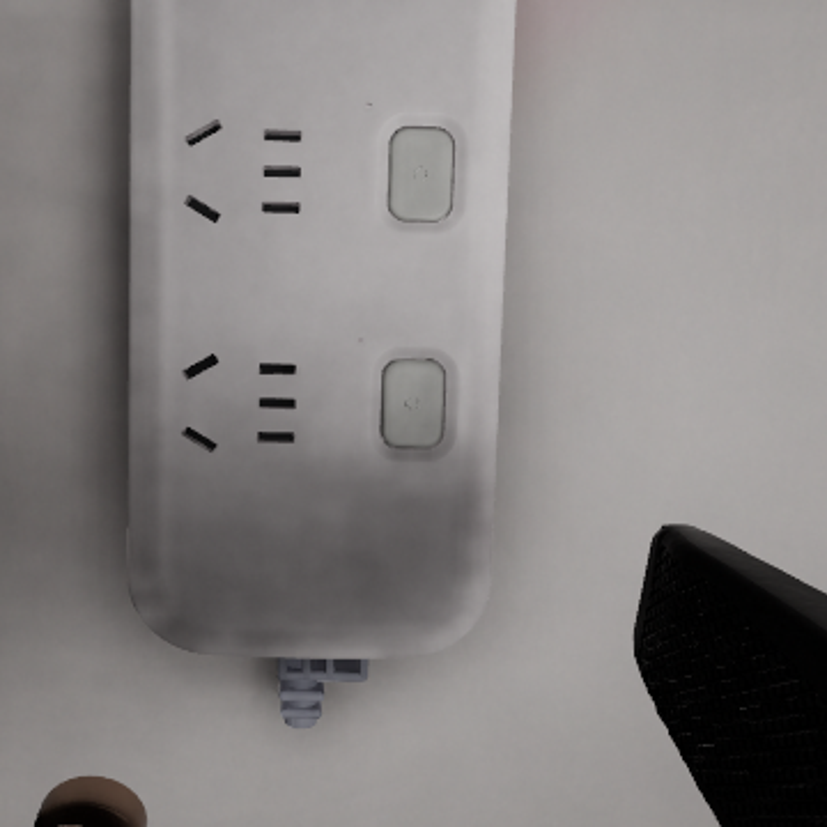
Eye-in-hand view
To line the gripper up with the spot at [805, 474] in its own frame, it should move 0.112m to the right and 0.015m down.
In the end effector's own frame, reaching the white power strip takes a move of 0.010m to the right, 0.025m up and 0.046m forward.
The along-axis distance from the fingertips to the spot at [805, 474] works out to 0.067m.
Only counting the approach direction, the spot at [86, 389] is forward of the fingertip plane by 0.070m.
